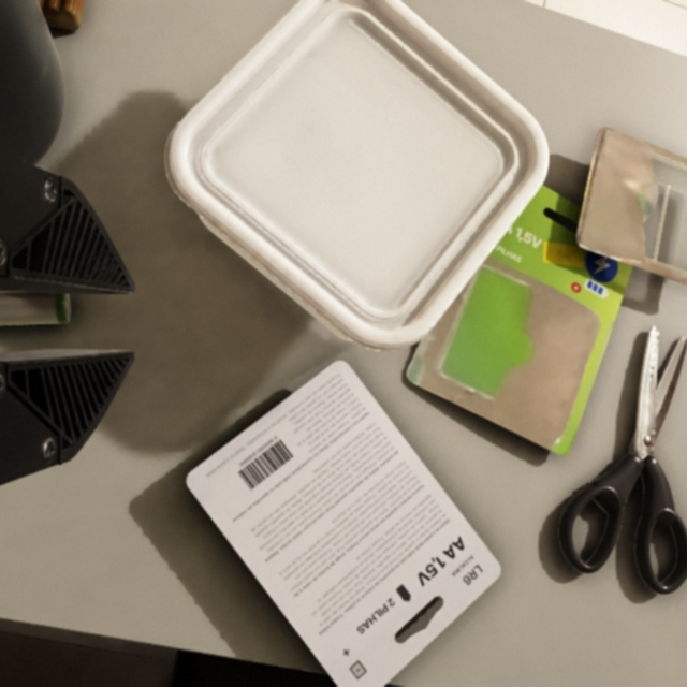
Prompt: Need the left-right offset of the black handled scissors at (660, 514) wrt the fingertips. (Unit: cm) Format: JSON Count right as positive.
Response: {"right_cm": 21.5}

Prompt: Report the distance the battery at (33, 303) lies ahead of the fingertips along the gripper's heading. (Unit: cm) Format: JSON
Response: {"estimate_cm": 6.5}

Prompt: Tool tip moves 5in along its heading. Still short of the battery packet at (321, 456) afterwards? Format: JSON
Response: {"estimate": false}

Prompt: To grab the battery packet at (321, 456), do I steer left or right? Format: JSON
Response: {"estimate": "right"}

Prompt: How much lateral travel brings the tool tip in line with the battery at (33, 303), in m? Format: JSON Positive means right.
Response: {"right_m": -0.055}

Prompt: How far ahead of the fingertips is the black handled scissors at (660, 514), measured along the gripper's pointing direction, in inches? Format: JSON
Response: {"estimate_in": 5.2}

